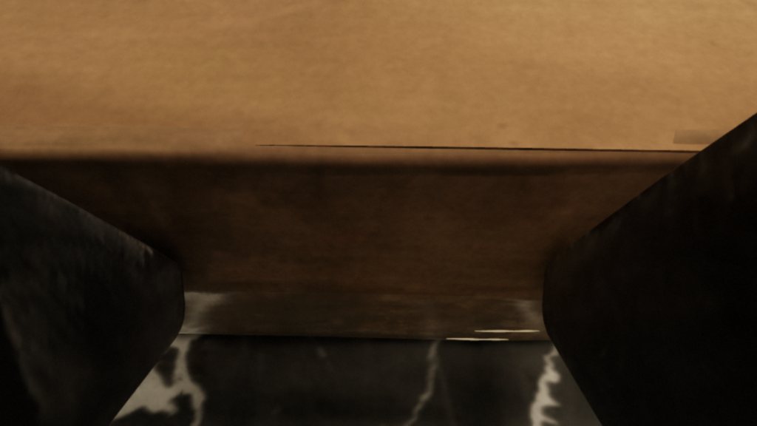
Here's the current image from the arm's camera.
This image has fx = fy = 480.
Q: aligned with the spot at x=488, y=393 within 2.4 cm?
A: No
Q: aligned with the spot at x=527, y=337 within 2.3 cm?
A: No
Q: aligned with the spot at x=571, y=19 within 2 cm?
A: No
Q: gripper pushed 3 cm where it points... still short of the spot at x=571, y=19?
A: No
Q: How far is it, along the gripper's heading, from the fingertips to the spot at x=527, y=337? Measure in centimetres. Tell me briefly.
A: About 1.7 cm, forward only.
